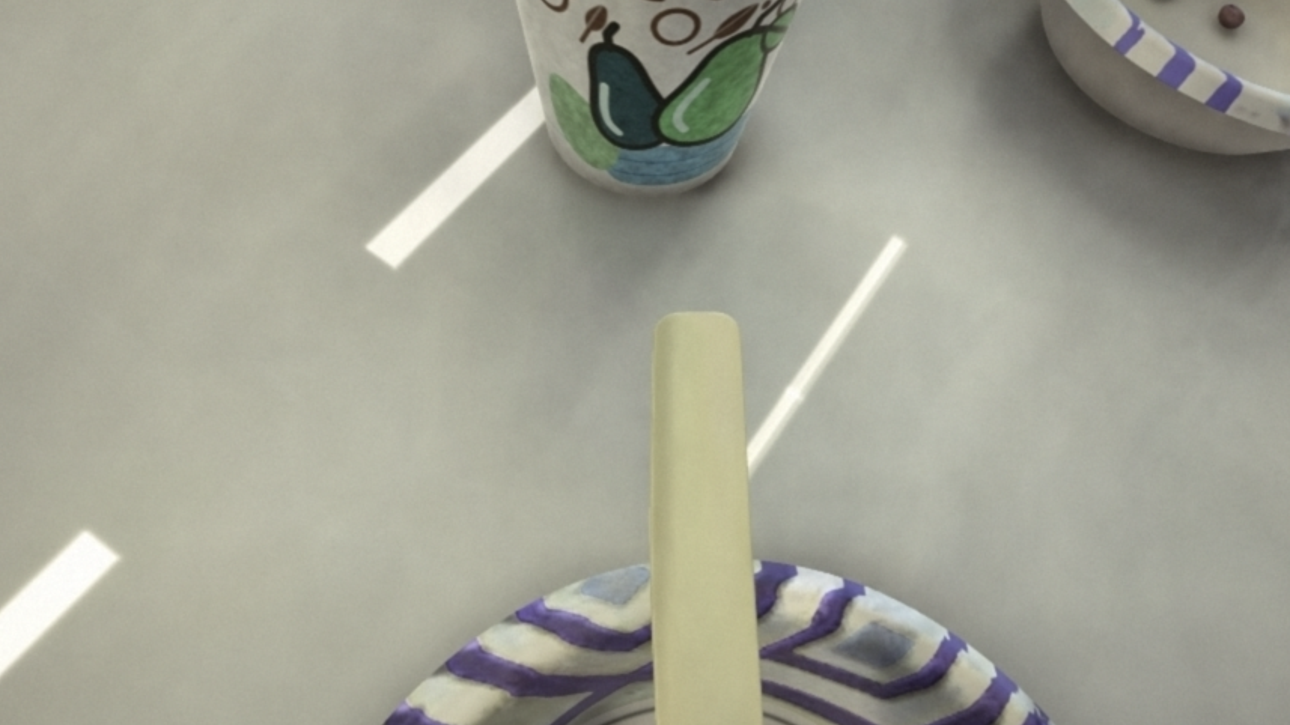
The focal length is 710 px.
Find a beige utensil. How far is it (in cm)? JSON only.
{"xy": [690, 361], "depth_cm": 9.2}
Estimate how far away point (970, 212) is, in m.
0.211
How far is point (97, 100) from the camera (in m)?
0.199
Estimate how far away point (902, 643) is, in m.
0.129
